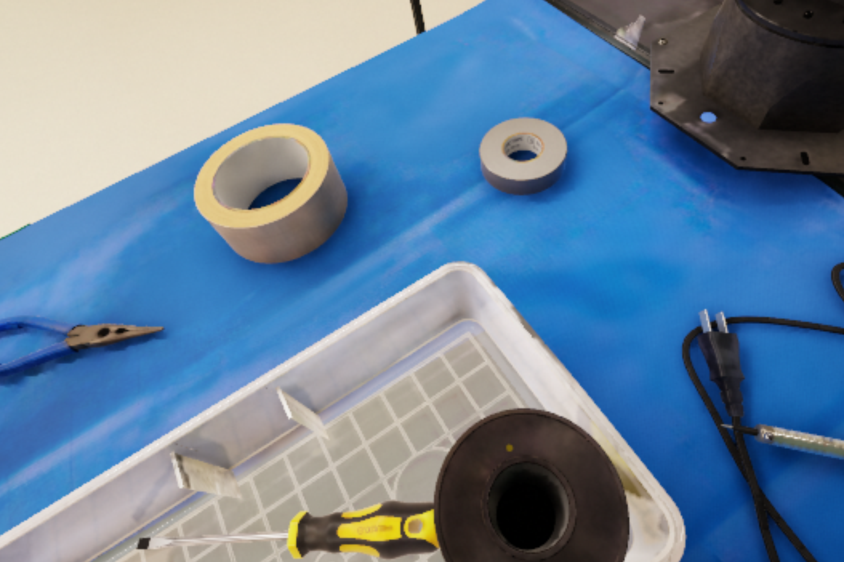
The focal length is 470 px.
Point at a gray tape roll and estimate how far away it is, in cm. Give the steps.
Pixel: (502, 173)
Opposite edges: (480, 156), (566, 156)
Apparent size = 566 - 480 = 86 px
Real size ~ 7.1 cm
Distance from the camera = focal length * real size / apparent size = 470 * 7.1 / 86 = 38.8 cm
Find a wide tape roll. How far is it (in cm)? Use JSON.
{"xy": [252, 154], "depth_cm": 40.0}
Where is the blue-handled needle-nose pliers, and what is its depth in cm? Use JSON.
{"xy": [98, 335], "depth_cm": 36.0}
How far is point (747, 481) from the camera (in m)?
0.262
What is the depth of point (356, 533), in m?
0.249
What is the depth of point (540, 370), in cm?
25.6
